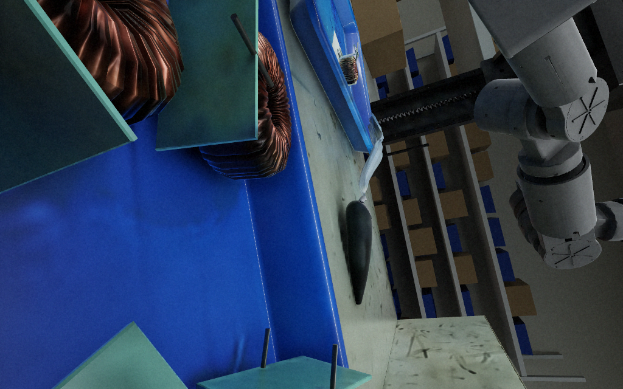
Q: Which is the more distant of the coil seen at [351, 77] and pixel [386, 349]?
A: The coil seen at [351, 77] is further.
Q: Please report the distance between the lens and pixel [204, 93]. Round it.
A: Roughly 8 centimeters from the viewpoint.
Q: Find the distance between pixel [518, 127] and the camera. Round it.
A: Depth: 32 centimeters.
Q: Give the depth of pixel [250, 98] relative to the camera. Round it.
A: Approximately 7 centimeters.
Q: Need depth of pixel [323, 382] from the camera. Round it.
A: About 9 centimeters from the camera.
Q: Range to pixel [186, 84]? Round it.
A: 8 centimeters.
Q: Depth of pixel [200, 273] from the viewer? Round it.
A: It's roughly 9 centimeters from the lens.
